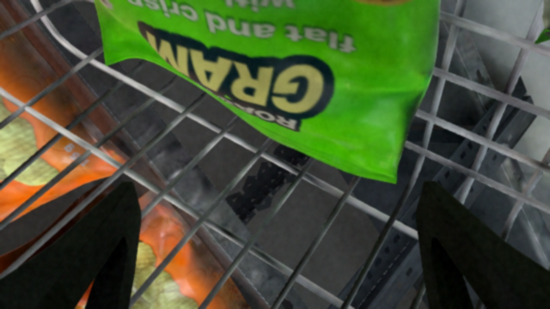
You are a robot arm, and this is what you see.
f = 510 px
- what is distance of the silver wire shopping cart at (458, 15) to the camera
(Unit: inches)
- 6.6 in
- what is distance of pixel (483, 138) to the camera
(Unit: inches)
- 8.0 in
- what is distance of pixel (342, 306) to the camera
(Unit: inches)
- 8.5 in
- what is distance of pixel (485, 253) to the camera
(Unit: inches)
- 3.9 in
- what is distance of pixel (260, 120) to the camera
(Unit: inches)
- 9.0 in
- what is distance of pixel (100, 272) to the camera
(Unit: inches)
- 5.0 in
